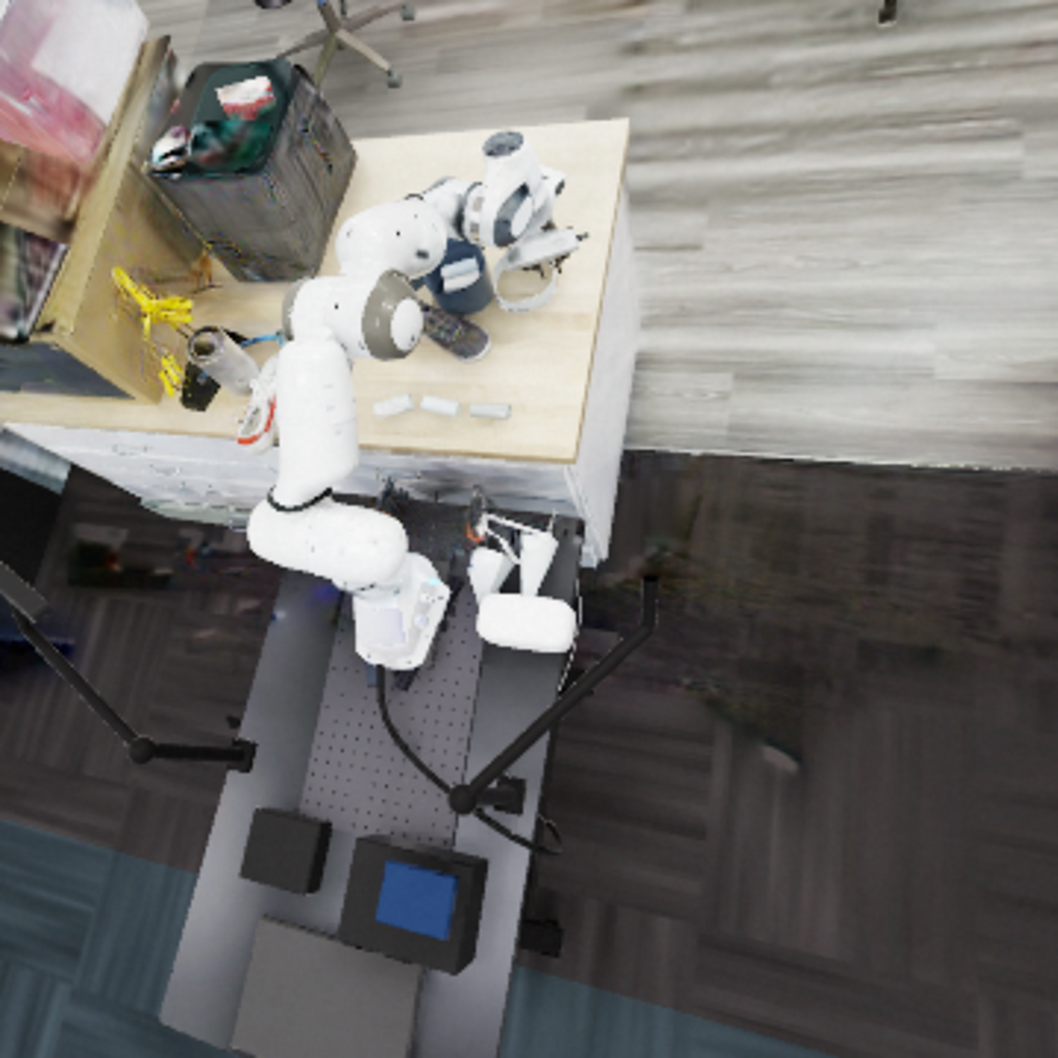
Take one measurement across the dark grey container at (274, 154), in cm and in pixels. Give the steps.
Physical size ≈ 42.1 cm
Edges: (191, 227), (331, 106)
Size in pixels = √((331 - 191)² + (227 - 106)²) = 185 px
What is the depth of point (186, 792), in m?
2.396
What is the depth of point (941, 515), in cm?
199.7
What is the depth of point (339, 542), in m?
1.057
